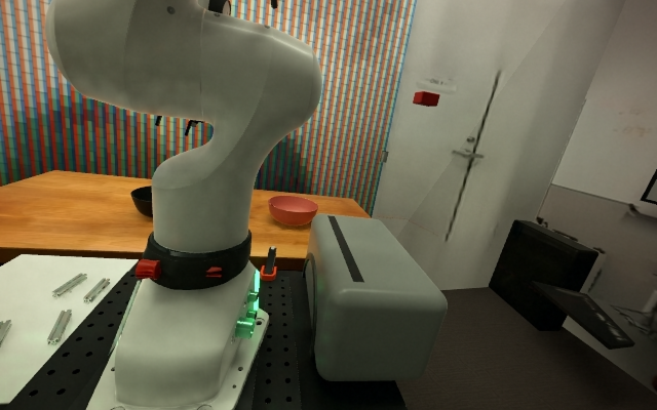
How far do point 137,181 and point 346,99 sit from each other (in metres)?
1.019

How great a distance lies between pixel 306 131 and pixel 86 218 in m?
0.973

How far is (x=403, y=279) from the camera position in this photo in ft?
1.262

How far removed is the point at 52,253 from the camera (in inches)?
22.86

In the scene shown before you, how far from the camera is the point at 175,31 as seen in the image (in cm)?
23.7

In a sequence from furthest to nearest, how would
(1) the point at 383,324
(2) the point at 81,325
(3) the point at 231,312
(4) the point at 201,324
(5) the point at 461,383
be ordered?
1. (5) the point at 461,383
2. (2) the point at 81,325
3. (1) the point at 383,324
4. (3) the point at 231,312
5. (4) the point at 201,324

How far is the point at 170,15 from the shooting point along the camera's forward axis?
0.232 metres

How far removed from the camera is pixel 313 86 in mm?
295

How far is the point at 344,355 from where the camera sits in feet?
1.169

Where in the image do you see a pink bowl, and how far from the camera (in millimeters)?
(303,215), 870 millimeters

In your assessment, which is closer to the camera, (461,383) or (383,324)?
(383,324)

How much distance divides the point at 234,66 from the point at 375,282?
297 millimetres

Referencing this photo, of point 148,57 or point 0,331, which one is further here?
point 0,331

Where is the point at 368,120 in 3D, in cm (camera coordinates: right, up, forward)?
(21.4, 45.8, 149.0)

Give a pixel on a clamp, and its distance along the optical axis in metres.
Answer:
(267, 272), 0.565 metres

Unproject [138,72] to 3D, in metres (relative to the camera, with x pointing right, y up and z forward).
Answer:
(-0.166, 0.116, 0.240)

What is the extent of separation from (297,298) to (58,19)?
48.9 cm

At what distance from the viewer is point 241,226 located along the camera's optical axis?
0.336 metres

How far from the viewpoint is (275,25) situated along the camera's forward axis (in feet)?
4.145
